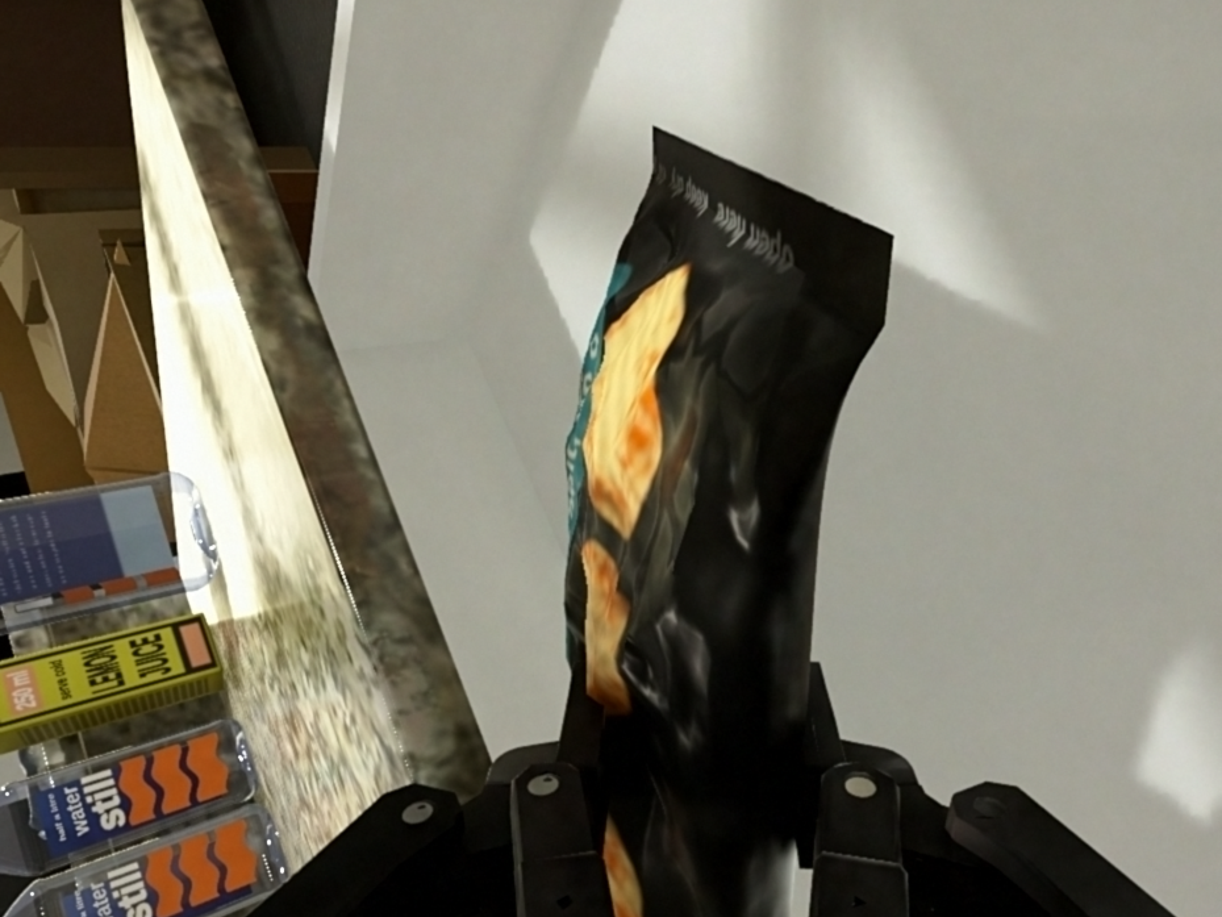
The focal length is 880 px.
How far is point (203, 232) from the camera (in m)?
0.293
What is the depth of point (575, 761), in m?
0.147
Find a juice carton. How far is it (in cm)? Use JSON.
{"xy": [192, 670], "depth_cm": 60.7}
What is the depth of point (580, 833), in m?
0.126
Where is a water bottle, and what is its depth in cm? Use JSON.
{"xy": [71, 557], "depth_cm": 43.4}
